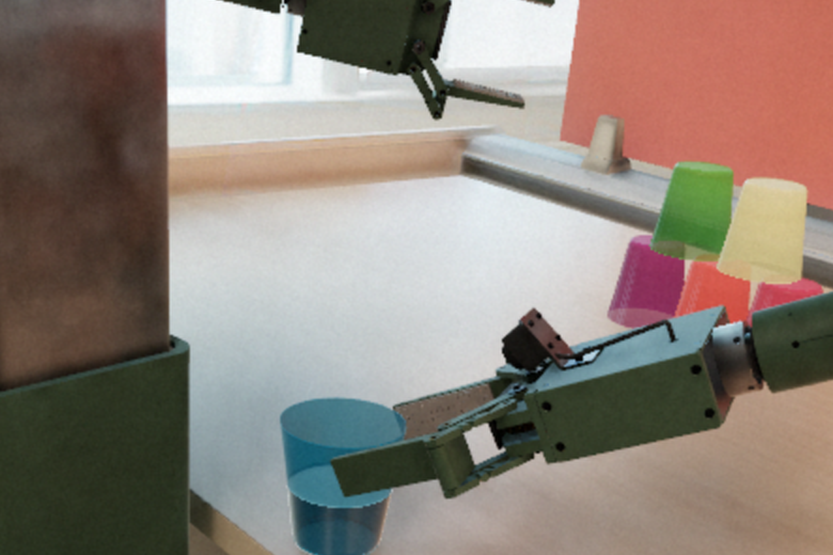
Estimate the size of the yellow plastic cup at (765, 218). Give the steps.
Physical span ~ 9.6 cm
Edges: (757, 281), (771, 178)
Span in pixels = sqrt((771 - 757)**2 + (281 - 178)**2) = 104 px
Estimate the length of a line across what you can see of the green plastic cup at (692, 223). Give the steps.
Physical span ~ 9.9 cm
Edges: (682, 259), (711, 163)
Span in pixels = sqrt((711 - 682)**2 + (259 - 163)**2) = 100 px
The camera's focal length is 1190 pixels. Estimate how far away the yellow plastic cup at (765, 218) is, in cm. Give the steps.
Depth = focal length * physical span / span in pixels = 1190 * 9.6 / 104 = 109.8 cm
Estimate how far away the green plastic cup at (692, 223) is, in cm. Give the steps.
Depth = focal length * physical span / span in pixels = 1190 * 9.9 / 100 = 117.8 cm
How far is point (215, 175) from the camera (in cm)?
163.7
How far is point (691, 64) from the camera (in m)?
1.57
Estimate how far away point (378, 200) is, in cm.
166.2
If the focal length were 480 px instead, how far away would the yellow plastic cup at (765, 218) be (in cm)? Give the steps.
Depth = focal length * physical span / span in pixels = 480 * 9.6 / 104 = 44.3 cm
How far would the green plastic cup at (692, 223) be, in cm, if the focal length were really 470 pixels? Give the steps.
Depth = focal length * physical span / span in pixels = 470 * 9.9 / 100 = 46.5 cm
